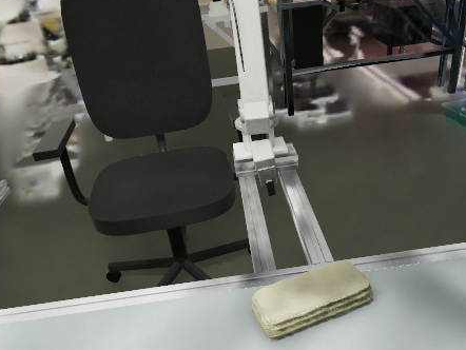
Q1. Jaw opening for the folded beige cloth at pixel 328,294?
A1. 60 millimetres.

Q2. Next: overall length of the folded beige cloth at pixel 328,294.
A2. 138 millimetres.

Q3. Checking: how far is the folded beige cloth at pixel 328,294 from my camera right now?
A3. 495 millimetres.

